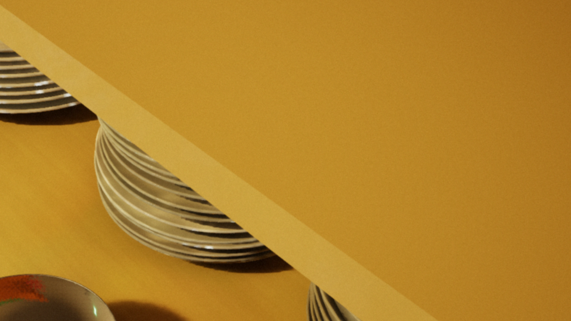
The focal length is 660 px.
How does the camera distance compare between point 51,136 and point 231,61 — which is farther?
point 51,136

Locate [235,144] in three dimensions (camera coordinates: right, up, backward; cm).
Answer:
(-1.5, 0.5, -19.8)

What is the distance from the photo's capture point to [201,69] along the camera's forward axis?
8.97 inches

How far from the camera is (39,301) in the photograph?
42.3cm

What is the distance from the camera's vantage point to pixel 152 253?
505 millimetres

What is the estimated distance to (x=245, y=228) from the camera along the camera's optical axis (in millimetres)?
198

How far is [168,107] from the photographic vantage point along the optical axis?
0.688 feet

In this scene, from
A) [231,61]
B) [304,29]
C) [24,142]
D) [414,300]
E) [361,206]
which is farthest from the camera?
[24,142]

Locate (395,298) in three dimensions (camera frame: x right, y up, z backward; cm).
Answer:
(2.7, -3.4, -16.3)

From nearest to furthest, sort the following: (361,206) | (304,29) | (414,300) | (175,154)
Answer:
1. (414,300)
2. (361,206)
3. (175,154)
4. (304,29)

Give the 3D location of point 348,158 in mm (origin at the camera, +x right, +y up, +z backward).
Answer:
(19, 1, -197)

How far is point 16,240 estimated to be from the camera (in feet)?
1.655

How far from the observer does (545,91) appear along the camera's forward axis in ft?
0.762

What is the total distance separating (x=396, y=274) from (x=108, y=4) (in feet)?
0.530

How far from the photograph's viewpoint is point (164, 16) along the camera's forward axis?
25.4cm

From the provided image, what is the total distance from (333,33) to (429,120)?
0.195 ft

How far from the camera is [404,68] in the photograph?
237mm

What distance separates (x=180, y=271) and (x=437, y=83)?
31.3cm

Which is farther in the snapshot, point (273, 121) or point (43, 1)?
point (43, 1)

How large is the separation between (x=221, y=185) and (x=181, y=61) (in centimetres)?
5.7

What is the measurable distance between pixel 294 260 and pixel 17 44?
14.8cm

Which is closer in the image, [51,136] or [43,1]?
[43,1]
